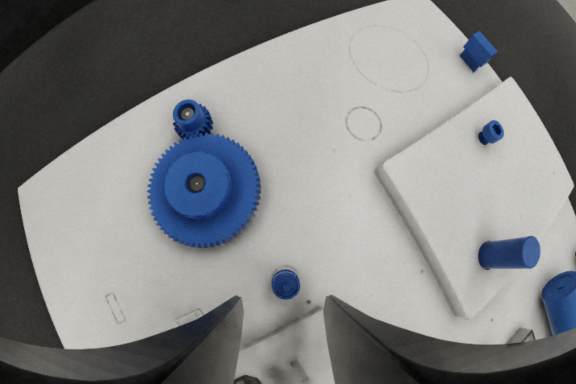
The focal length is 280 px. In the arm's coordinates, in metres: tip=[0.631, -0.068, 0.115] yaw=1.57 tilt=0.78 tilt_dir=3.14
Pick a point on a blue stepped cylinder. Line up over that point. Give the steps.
Blue stepped cylinder: pixel (280, 286)
Spot straight below the gripper: (282, 295)
Gap right in the picture ≈ -0.002 m
Gap up in the picture ≈ 0.005 m
Picture right, in the arm's axes = (cos(yaw), sin(yaw)) = (cos(1.57), sin(1.57)) = (0.001, 1.000)
Picture up, in the arm's axes = (-sin(yaw), cos(yaw)) = (-1.000, 0.001)
Move = gap right × picture right + gap up × picture up = -0.002 × (0.001, 1.000) + 0.005 × (-1.000, 0.001) = (-0.005, -0.002) m
New position = tip + move = (0.631, -0.068) + (-0.005, -0.002) = (0.626, -0.070) m
Distance to move = √((-0.005)² + (-0.002)²) = 0.005 m
Already lined up (within 0.02 m)? 0.005 < 0.02, so yes
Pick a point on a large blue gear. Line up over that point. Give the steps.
Large blue gear: pixel (220, 173)
Spot straight below the gripper: (282, 295)
Gap right in the picture ≈ -0.030 m
Gap up in the picture ≈ 0.058 m
Picture right, in the arm's axes = (cos(yaw), sin(yaw)) = (cos(1.57), sin(1.57)) = (0.001, 1.000)
Picture up, in the arm's axes = (-sin(yaw), cos(yaw)) = (-1.000, 0.001)
Move = gap right × picture right + gap up × picture up = -0.030 × (0.001, 1.000) + 0.058 × (-1.000, 0.001) = (-0.058, -0.030) m
New position = tip + move = (0.631, -0.068) + (-0.058, -0.030) = (0.573, -0.098) m
Distance to move = √((-0.058)² + (-0.030)²) = 0.065 m
Already lined up (within 0.02 m)? 0.065 ≥ 0.02, so no
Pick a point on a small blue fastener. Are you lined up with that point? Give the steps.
Small blue fastener: pixel (495, 128)
Spot straight below the gripper: (282, 295)
Gap right in the picture ≈ 0.131 m
Gap up in the picture ≈ 0.085 m
Picture right, in the arm's axes = (cos(yaw), sin(yaw)) = (cos(1.57), sin(1.57)) = (0.001, 1.000)
Picture up, in the arm's axes = (-sin(yaw), cos(yaw)) = (-1.000, 0.001)
Move = gap right × picture right + gap up × picture up = 0.131 × (0.001, 1.000) + 0.085 × (-1.000, 0.001) = (-0.085, 0.131) m
New position = tip + move = (0.631, -0.068) + (-0.085, 0.131) = (0.546, 0.063) m
Distance to move = √((-0.085)² + 0.131²) = 0.156 m
Lined up (within 0.02 m)? 0.156 ≥ 0.02, so no
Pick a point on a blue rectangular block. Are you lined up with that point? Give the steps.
Blue rectangular block: pixel (479, 50)
Spot straight below the gripper: (282, 295)
Gap right in the picture ≈ 0.146 m
Gap up in the picture ≈ 0.151 m
Picture right, in the arm's axes = (cos(yaw), sin(yaw)) = (cos(1.57), sin(1.57)) = (0.001, 1.000)
Picture up, in the arm's axes = (-sin(yaw), cos(yaw)) = (-1.000, 0.001)
Move = gap right × picture right + gap up × picture up = 0.146 × (0.001, 1.000) + 0.151 × (-1.000, 0.001) = (-0.151, 0.146) m
New position = tip + move = (0.631, -0.068) + (-0.151, 0.146) = (0.480, 0.078) m
Distance to move = √((-0.151)² + 0.146²) = 0.210 m
Lined up (within 0.02 m)? 0.210 ≥ 0.02, so no
